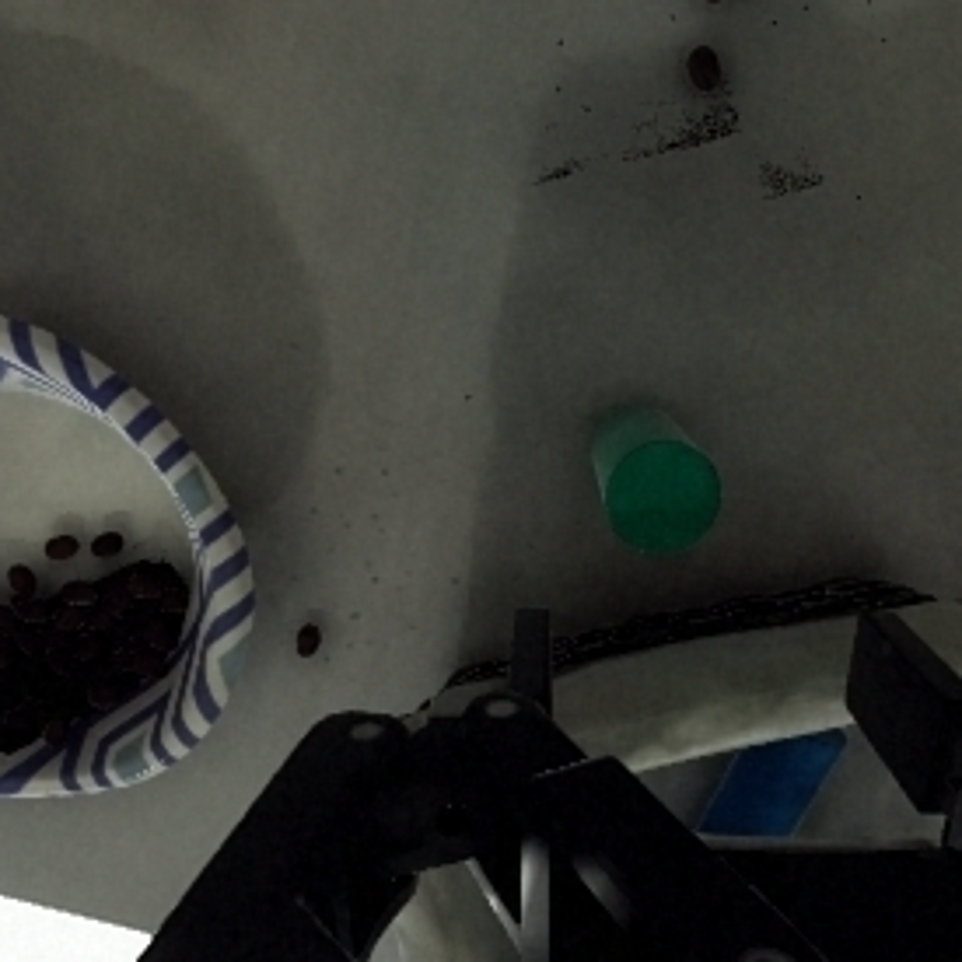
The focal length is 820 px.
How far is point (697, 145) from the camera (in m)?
0.229
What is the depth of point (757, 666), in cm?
21.1
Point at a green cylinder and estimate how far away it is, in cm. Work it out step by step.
Pixel: (669, 470)
Opposite edges: (609, 518), (692, 444)
Span in the image = sqrt((692 - 609)**2 + (518 - 444)**2) = 111 px
Physical span ~ 2.7 cm
Depth = focal length * physical span / span in the image = 820 * 2.7 / 111 = 19.9 cm
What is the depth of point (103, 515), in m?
0.261
